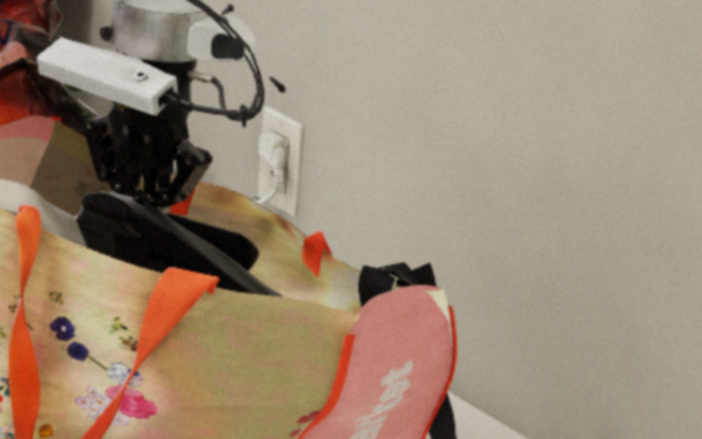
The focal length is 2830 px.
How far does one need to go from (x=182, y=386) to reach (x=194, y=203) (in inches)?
12.46

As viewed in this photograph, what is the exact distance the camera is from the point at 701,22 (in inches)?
105.82

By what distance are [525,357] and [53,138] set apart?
1.884 feet

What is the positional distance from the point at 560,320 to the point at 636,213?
17.7 centimetres

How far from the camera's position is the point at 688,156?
2737mm

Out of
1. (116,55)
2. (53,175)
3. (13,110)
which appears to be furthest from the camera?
(13,110)

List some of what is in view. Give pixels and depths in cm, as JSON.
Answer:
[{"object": "white wall plug", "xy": [276, 157], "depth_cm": 322.2}, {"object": "wall outlet", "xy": [292, 127], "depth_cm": 321.4}]

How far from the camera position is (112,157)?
8.662 ft

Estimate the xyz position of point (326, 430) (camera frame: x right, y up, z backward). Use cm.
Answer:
(-2.3, -19.8, -264.3)

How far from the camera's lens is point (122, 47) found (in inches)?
99.86

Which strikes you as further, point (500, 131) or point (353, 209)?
point (353, 209)

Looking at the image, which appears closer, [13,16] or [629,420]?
[629,420]

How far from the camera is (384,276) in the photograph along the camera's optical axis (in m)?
2.703

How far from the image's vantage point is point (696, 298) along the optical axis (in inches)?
108.95

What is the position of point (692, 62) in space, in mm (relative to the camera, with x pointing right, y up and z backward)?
(327, 150, -2707)

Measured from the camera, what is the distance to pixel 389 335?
265.0 cm

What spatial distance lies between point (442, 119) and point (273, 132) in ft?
0.958

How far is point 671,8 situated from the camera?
8.905ft
